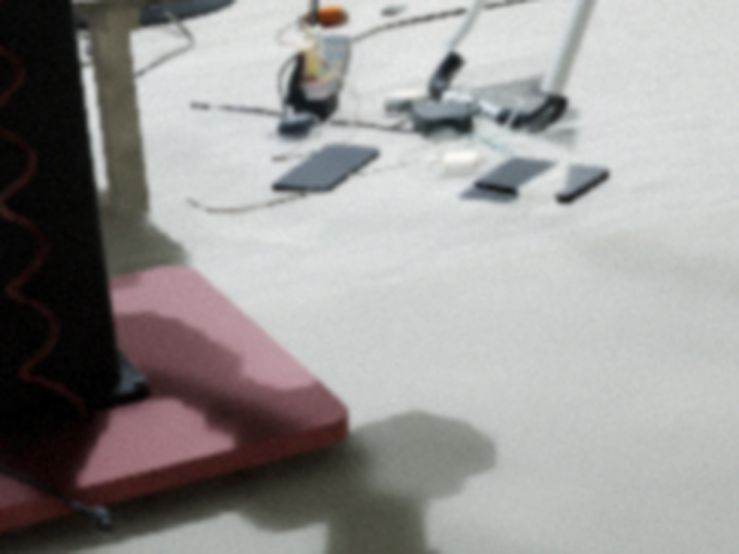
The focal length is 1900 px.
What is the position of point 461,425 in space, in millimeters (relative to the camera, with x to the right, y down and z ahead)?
(83, 132, 1706)

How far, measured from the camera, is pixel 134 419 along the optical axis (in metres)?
1.680

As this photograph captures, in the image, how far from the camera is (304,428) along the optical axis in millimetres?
1632

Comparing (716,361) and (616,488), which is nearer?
(616,488)

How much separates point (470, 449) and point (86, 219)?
38.3 centimetres

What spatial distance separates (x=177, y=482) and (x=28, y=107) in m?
0.333

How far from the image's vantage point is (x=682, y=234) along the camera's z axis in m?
2.138

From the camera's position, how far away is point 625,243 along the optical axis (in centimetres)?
212.5

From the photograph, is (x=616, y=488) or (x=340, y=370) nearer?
(x=616, y=488)

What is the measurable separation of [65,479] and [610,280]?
68.4 cm

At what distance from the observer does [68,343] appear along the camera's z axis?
1.690 metres

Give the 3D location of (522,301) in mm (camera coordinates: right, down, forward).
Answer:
(159, 26, 1982)

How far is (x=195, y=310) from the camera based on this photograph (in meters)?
1.917

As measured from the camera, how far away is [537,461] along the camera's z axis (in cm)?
162.4

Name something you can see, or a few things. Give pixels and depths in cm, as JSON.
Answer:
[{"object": "black phone", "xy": [322, 168], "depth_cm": 243.6}]

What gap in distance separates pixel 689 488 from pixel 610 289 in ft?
1.550

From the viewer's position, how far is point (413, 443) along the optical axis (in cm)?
168.0

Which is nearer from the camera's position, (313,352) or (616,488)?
(616,488)
